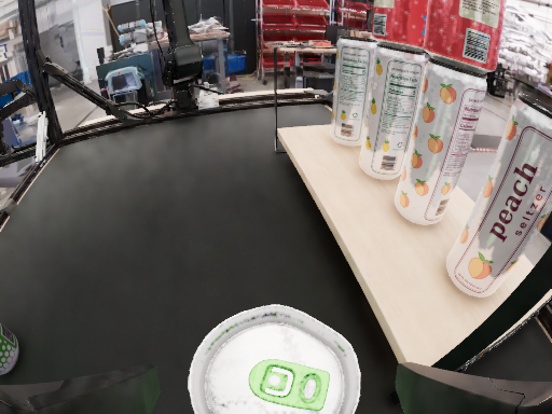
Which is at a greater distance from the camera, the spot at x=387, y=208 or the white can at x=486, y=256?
the spot at x=387, y=208
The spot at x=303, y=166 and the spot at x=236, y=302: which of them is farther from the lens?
the spot at x=303, y=166
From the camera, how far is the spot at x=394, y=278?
around 20.4 centimetres
